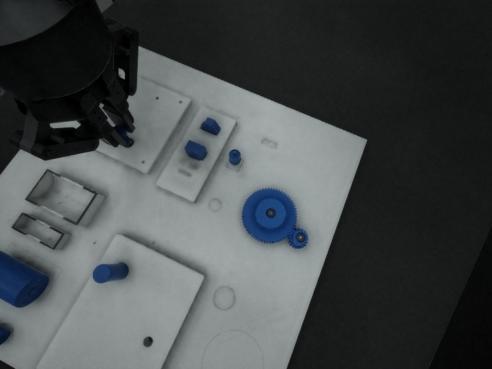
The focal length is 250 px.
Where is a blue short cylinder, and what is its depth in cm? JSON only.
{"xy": [114, 273], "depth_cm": 22.7}
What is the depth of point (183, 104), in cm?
31.6
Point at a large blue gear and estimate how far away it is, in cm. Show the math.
Position in the image: (257, 209)
Edge pixels: (242, 215), (295, 215)
Span in pixels = 295 − 242 = 53 px
Real span ≈ 6.0 cm
Distance from the camera = focal length × real span / span in pixels = 250 × 6.0 / 53 = 28.3 cm
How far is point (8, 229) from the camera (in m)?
0.277
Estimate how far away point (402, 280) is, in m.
0.279
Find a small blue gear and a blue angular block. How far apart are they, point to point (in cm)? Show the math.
Small blue gear: pixel (296, 243), depth ≈ 26.3 cm
Blue angular block: pixel (201, 153), depth ≈ 28.1 cm
Difference in the image plane ≈ 14.3 cm
Depth difference = 28.1 − 26.3 = 1.8 cm
Straight-line distance = √(difference in the image plane² + depth difference²) = √(14.3² + 1.8²) = 14.4 cm
